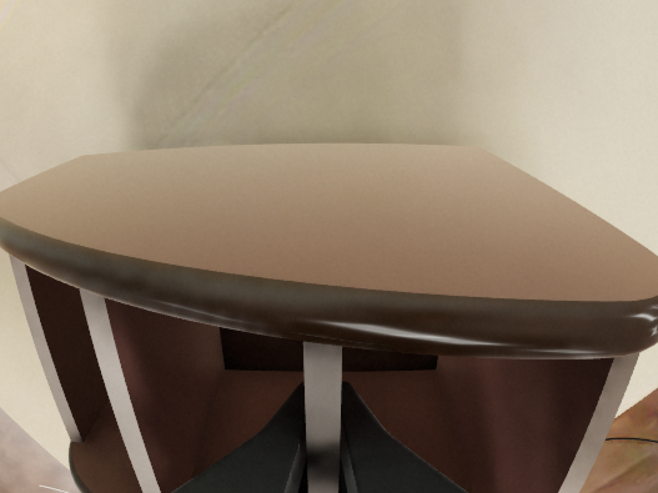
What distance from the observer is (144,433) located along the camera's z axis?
101 millimetres

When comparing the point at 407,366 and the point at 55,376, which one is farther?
the point at 407,366

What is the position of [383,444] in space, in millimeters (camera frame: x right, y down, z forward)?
(9, 32, 70)

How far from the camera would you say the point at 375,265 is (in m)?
0.061

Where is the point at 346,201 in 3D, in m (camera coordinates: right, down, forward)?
(0.003, -0.009, 0.090)

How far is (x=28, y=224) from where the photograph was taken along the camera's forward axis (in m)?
0.081

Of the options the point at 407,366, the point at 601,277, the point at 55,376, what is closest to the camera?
the point at 601,277

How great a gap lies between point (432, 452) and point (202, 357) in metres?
0.088

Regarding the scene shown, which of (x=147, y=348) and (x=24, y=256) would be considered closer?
(x=24, y=256)

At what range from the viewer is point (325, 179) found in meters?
0.109

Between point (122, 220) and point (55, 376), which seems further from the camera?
point (55, 376)

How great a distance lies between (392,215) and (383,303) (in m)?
0.032

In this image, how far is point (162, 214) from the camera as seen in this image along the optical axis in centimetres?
8.4

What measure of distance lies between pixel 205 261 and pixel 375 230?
0.091 ft

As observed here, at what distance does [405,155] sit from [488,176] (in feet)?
0.109

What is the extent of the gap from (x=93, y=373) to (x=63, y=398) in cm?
2.2

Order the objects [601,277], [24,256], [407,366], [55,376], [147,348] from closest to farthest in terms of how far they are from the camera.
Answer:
[601,277], [24,256], [147,348], [55,376], [407,366]

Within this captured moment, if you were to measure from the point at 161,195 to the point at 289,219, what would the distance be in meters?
0.035

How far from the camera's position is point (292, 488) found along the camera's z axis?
64 mm

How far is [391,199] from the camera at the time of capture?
0.092 meters

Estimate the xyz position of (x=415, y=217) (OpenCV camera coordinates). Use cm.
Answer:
(1.5, -0.5, 8.1)

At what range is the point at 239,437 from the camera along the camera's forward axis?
0.507 feet

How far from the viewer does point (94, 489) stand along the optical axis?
125 millimetres
